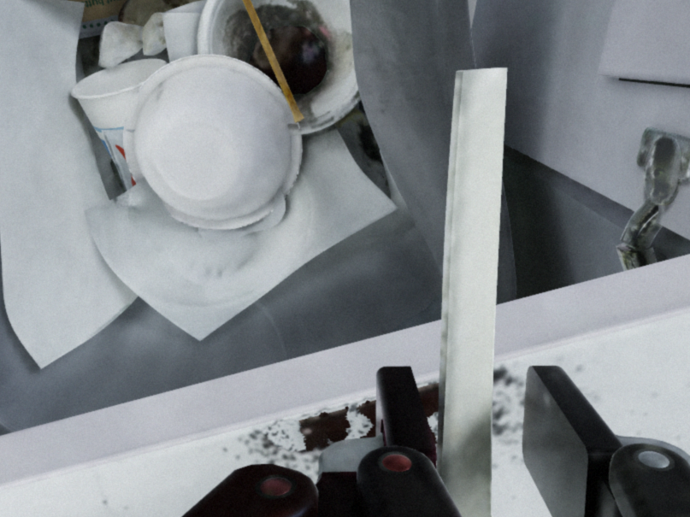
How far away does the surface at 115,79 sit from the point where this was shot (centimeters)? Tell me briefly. Somewhere near 75.0 cm.
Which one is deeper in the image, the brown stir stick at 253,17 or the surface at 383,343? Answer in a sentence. That would be the brown stir stick at 253,17.
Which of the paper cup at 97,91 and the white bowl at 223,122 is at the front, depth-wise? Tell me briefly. the white bowl
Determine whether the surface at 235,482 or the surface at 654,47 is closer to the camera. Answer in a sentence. The surface at 235,482 sits closer.
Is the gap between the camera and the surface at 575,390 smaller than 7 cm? no
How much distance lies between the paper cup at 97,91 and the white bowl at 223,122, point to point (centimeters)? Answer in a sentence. My estimate is 17.8 cm.
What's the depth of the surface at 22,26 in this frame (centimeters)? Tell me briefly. About 62.6 cm.
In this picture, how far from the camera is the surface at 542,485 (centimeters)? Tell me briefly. Depth: 15.9 cm.
